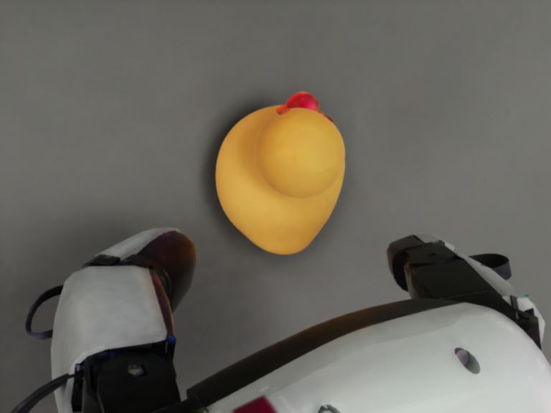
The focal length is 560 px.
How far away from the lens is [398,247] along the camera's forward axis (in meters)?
0.207

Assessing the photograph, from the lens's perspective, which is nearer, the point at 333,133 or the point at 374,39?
the point at 333,133

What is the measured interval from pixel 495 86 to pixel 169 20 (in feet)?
0.601

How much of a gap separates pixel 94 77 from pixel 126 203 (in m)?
0.064

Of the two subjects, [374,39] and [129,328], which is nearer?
[129,328]

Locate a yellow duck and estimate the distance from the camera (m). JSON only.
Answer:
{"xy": [284, 193], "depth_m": 0.242}

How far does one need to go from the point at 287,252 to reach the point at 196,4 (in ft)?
0.436

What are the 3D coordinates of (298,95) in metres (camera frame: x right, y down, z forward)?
(0.010, -0.049, 0.244)

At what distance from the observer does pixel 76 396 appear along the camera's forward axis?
0.533 ft

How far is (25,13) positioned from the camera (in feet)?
0.874

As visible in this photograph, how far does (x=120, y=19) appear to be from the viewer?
275 millimetres

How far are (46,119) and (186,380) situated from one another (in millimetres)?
152

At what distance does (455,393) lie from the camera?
0.099 meters

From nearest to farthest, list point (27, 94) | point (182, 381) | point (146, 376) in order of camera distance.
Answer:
1. point (146, 376)
2. point (27, 94)
3. point (182, 381)

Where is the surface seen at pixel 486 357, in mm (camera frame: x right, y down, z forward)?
(40, 29, 105)

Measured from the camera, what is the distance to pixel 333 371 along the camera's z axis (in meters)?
0.101

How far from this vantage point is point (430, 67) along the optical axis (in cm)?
30.7

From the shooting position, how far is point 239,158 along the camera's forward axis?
263 millimetres
